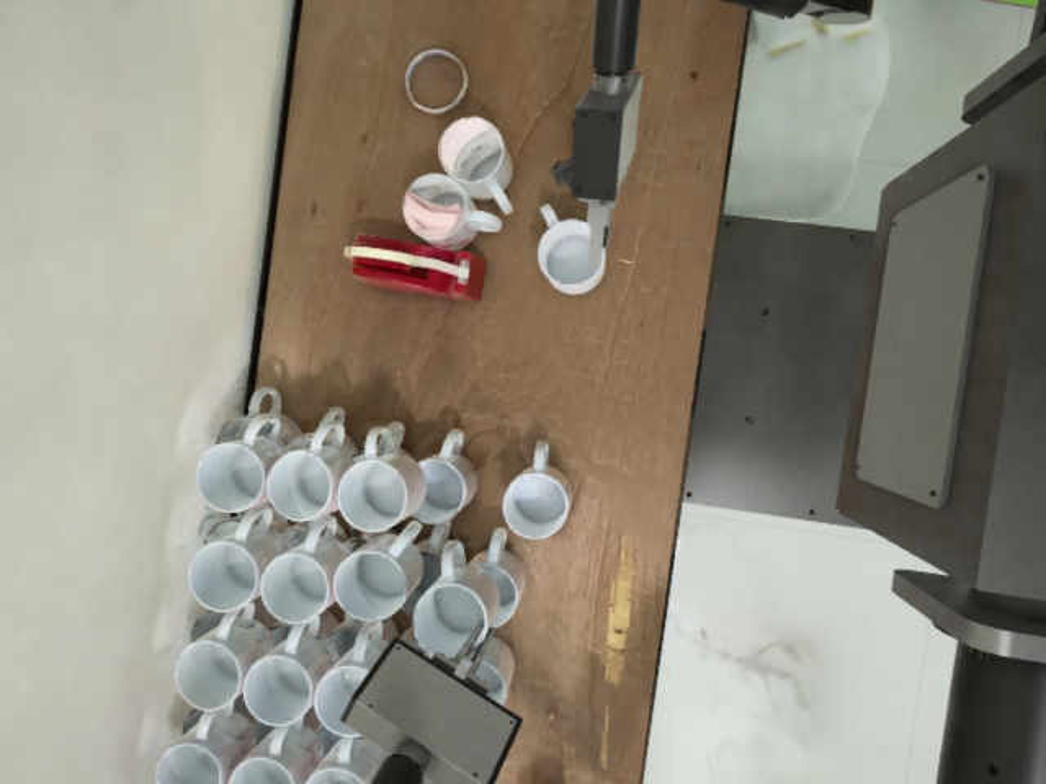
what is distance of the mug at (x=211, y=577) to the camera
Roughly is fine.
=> Around 0.98 meters.
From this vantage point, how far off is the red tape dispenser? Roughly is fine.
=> Around 1.05 meters.
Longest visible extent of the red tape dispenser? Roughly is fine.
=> Around 0.19 meters.
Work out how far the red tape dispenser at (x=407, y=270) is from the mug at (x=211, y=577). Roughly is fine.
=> Around 0.46 meters.
